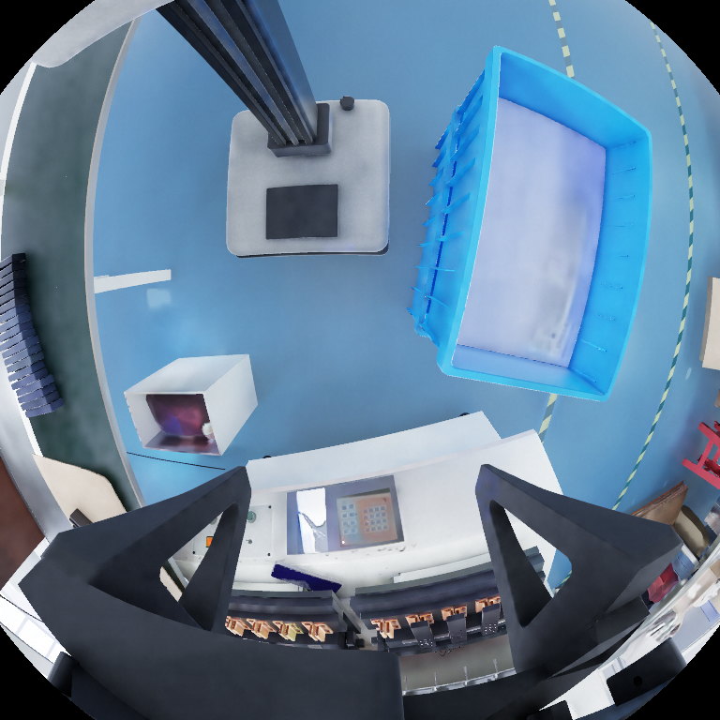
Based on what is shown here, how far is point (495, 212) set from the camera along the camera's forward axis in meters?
0.551

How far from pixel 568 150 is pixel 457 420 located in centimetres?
92.5

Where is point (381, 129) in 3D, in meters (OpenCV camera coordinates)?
(0.058, -0.630, 0.680)

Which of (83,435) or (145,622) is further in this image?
(83,435)

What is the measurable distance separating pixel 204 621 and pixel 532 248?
0.737 meters

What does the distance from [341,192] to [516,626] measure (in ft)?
2.838

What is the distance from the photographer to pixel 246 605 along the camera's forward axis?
494mm

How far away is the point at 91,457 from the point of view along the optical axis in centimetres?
41.2

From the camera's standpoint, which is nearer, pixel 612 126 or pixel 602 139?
pixel 612 126

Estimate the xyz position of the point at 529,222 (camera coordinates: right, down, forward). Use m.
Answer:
(0.367, -0.298, 0.553)

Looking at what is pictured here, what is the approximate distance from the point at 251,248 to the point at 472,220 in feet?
2.023

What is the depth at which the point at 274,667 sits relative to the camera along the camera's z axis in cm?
2.5

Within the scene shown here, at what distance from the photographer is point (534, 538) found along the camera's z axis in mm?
507

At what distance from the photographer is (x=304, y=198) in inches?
29.07

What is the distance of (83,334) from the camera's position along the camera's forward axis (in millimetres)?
337

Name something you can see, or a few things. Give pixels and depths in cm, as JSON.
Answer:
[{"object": "phone", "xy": [281, 573], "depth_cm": 53.3}, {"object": "blue crate", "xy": [595, 328], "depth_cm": 56.5}, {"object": "beige flat sheet", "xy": [89, 487], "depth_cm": 43.7}]

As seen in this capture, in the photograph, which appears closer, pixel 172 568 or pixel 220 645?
pixel 220 645

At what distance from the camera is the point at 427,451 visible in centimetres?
94.6
